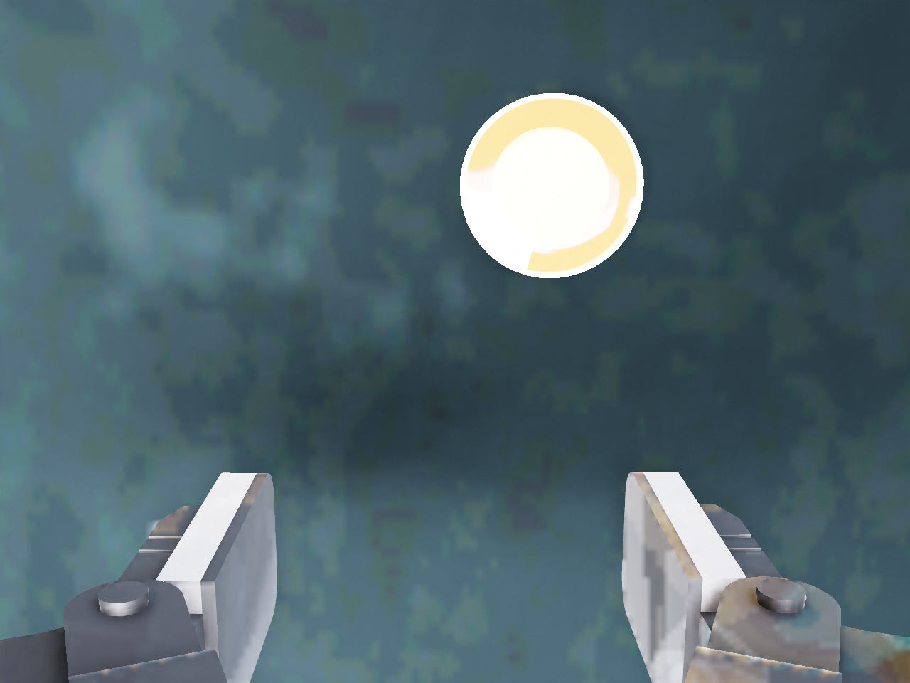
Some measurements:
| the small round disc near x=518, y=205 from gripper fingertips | 55 mm |
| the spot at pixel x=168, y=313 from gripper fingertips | 64 mm |
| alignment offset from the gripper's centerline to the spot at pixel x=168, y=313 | left 48 mm, then up 27 mm |
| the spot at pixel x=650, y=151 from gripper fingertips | 72 mm |
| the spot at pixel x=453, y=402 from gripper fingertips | 35 mm |
